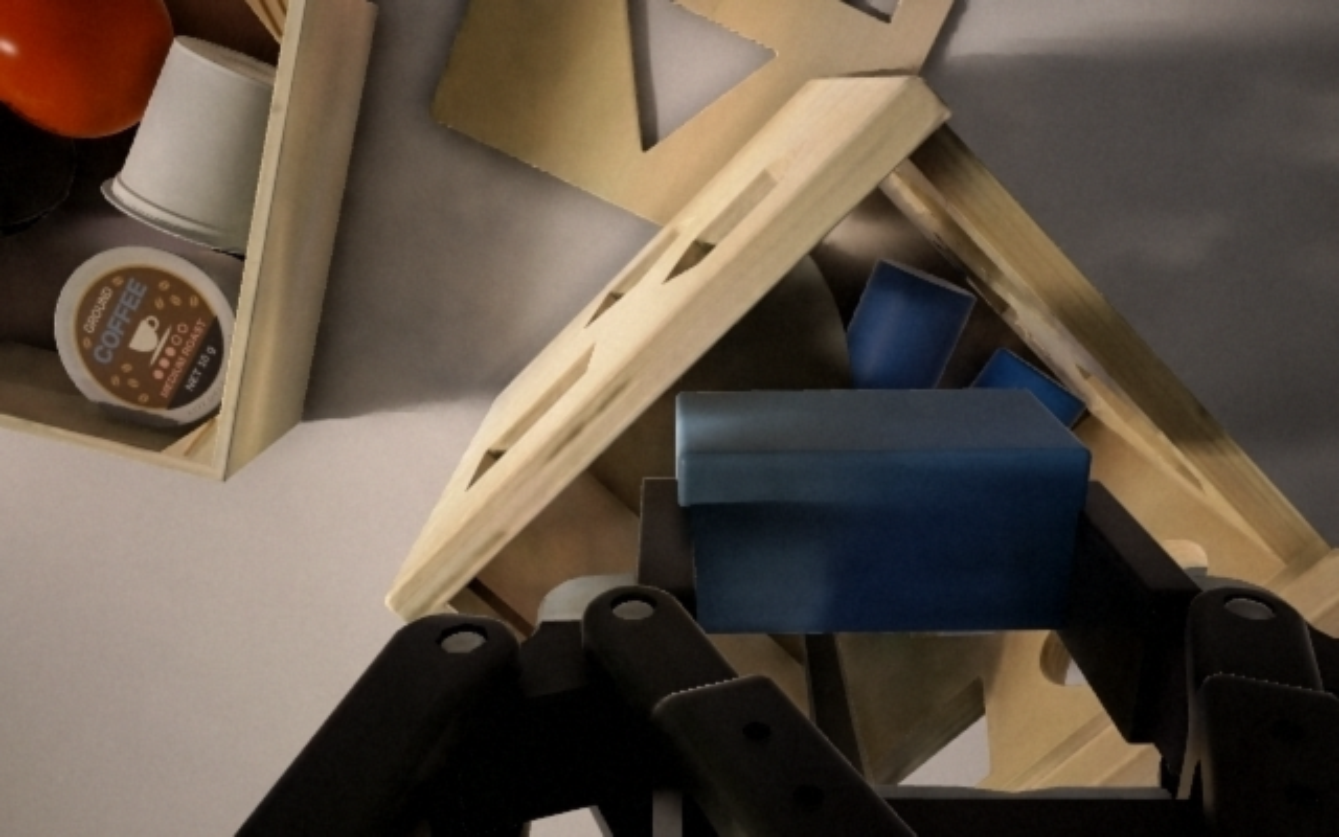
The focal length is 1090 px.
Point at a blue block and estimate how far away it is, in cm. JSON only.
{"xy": [984, 547], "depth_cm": 15.6}
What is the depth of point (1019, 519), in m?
0.154
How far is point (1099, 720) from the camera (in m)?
0.239
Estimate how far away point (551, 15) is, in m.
0.315
